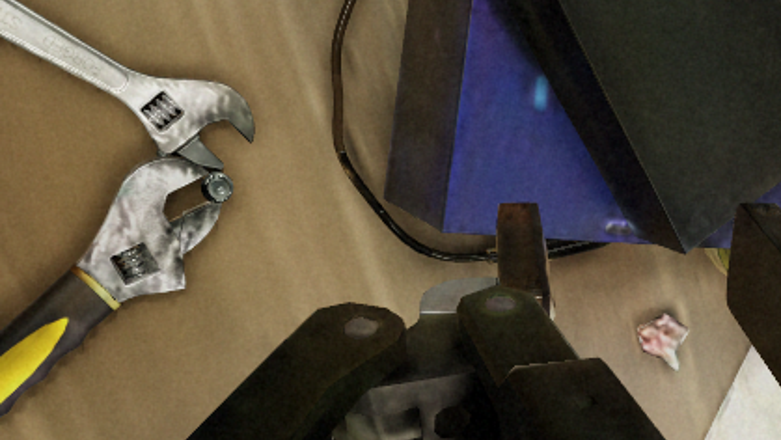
Input: What's the left-right separation from the fingertips to the silver wrench @ (x=198, y=99) (millimetres)? Return JSON. Positive means left.
Output: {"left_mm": 149}
Input: As seen by the hand camera, should the hand move up or down to line up on the adjustable wrench @ (x=164, y=248)? Return JSON.
Output: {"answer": "down"}
Input: Identify whether the blue box @ (x=459, y=170) is left or right of the gripper in the image. Return JSON.
Output: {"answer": "left"}
Input: Check whether the adjustable wrench @ (x=164, y=248) lies right of the TCP. Return JSON.
Output: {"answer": false}
Input: How much reach is still needed along the approach axis to get level with the blue box @ (x=459, y=170) (millimetres)? Return JSON.
Output: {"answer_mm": 199}
